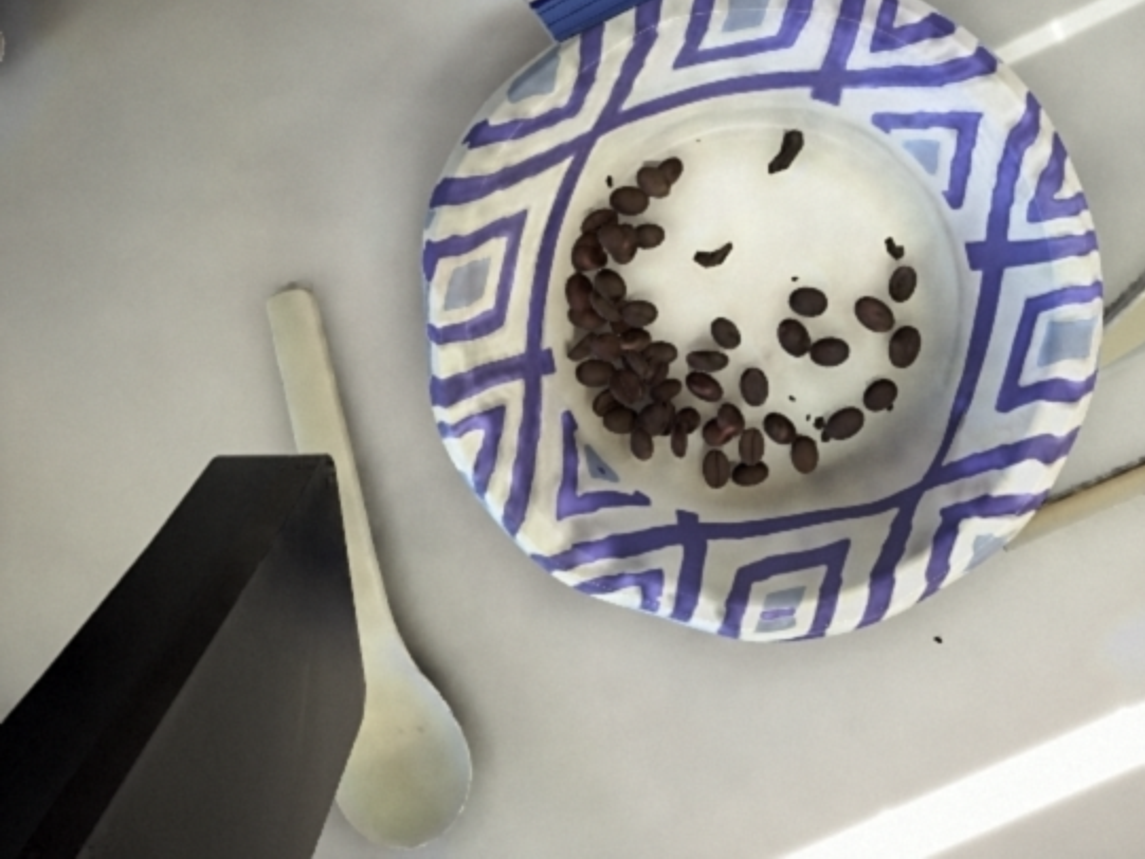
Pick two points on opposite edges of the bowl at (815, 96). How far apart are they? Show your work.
Actual size ~ 15.1 cm
Opposite edges: (450, 457), (1072, 166)
Size in the image = sqrt((1072 - 450)**2 + (457 - 166)**2) = 687 px
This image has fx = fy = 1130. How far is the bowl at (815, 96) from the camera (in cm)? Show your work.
Depth = focal length * actual size / size in the image = 1130 * 15.1 / 687 = 24.8 cm
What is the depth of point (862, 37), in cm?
24.6
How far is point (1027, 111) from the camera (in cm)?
24.3
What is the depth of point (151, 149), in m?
0.29
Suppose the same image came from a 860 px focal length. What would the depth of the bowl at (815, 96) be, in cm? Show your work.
Depth = focal length * actual size / size in the image = 860 * 15.1 / 687 = 18.9 cm
